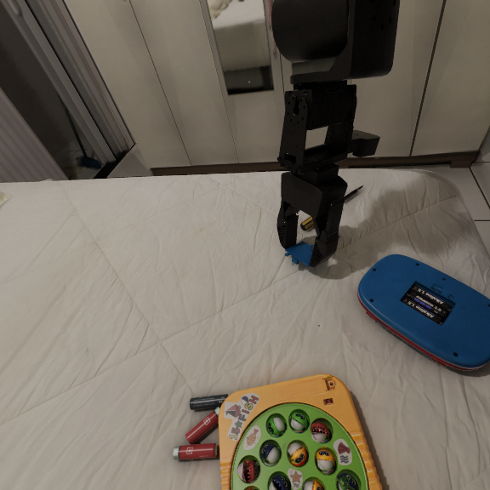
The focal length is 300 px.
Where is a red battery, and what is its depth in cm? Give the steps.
Pixel: (194, 449)
Endpoints: (172, 453), (216, 450)
Span in the image = √((216 - 172)² + (453 - 450)²) = 44 px
Actual span ≈ 5.2 cm
Depth = focal length × actual span / span in the image = 300 × 5.2 / 44 = 35.5 cm
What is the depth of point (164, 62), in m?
1.533
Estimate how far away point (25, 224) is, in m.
0.765
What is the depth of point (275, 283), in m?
0.507
